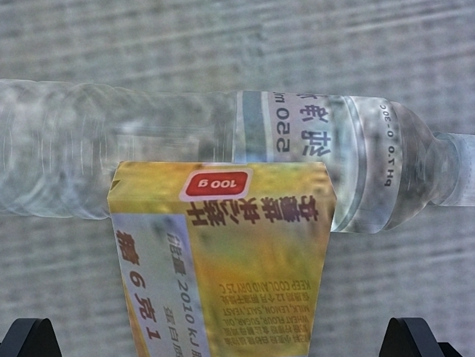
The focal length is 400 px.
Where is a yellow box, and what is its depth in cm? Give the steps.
Pixel: (190, 248)
Endpoints: (119, 262), (323, 262)
Size in the image = 323 - 119 = 204 px
True size: about 6.9 cm
Distance = focal length * true size / size in the image = 400 * 6.9 / 204 = 13.5 cm
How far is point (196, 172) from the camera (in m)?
0.133
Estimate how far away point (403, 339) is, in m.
0.093
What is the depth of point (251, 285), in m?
0.142
